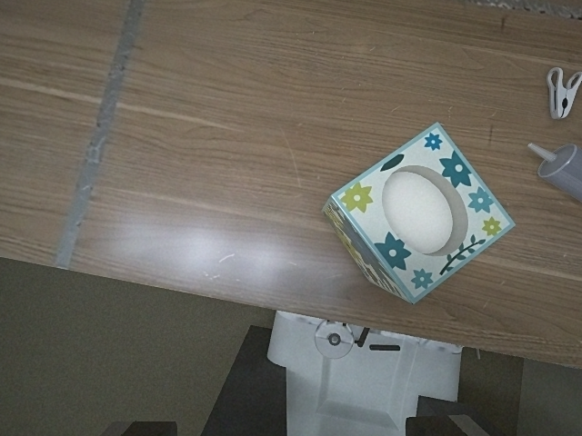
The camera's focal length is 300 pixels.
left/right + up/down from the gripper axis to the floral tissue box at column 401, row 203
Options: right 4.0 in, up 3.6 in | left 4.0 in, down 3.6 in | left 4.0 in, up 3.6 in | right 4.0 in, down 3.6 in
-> right 4.0 in, up 3.6 in
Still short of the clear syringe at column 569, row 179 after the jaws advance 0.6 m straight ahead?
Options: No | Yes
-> No
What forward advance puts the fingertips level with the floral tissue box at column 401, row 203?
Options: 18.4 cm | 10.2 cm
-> 18.4 cm
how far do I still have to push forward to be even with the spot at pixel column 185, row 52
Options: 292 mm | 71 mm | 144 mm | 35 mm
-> 292 mm
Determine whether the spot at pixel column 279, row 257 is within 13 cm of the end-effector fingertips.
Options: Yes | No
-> No
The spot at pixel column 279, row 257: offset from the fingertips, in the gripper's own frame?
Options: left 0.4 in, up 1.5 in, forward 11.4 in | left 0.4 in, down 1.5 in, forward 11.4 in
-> left 0.4 in, up 1.5 in, forward 11.4 in
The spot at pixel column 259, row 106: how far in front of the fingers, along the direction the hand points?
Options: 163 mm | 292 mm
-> 292 mm
